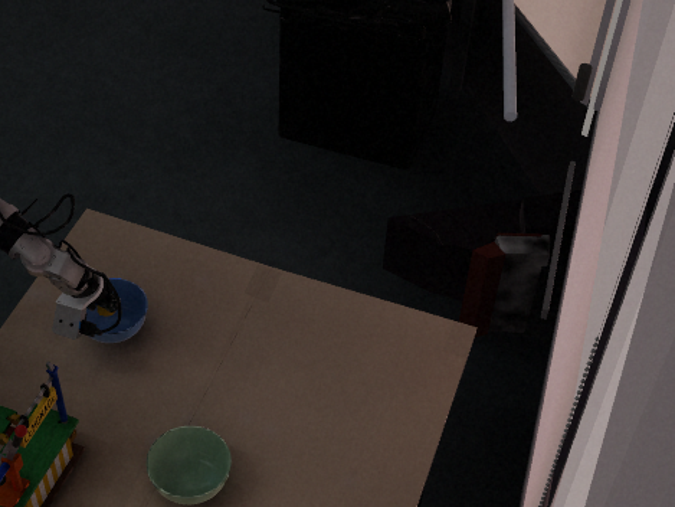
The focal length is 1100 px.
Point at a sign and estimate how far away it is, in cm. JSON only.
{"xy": [49, 392], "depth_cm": 162.8}
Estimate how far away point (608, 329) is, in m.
2.27
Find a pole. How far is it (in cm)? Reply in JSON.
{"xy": [53, 370], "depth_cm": 162.3}
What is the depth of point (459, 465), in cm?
264.2
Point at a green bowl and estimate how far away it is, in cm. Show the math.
Location: (187, 474)
Edge pixels: (145, 465), (231, 465)
Span in pixels = 231 - 145 = 86 px
Real span ≈ 13.3 cm
Distance = focal length · real span / span in pixels = 1100 · 13.3 / 86 = 170.1 cm
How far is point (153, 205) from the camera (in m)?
3.31
